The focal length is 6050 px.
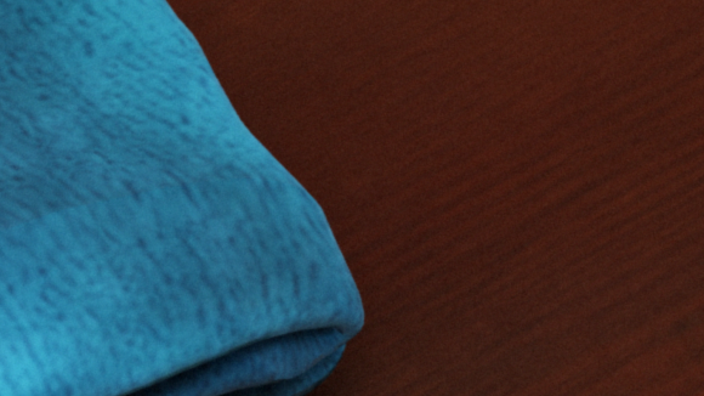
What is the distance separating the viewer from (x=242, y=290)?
1.04 meters

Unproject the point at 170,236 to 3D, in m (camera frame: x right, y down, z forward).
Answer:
(-0.031, 0.007, 1.044)

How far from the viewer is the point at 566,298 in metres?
1.11

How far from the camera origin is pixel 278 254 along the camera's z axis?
3.464 ft

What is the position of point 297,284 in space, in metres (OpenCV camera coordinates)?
(-0.009, 0.015, 1.055)

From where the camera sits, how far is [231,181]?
1061 mm

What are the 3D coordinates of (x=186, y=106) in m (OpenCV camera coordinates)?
(-0.030, -0.016, 1.080)

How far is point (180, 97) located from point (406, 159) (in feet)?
0.25

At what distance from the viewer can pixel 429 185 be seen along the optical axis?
1.14 meters

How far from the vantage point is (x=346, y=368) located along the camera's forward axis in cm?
110.0

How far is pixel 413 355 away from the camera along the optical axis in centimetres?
110.2

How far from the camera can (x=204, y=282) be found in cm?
104.1

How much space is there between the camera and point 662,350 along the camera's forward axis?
109.9 centimetres
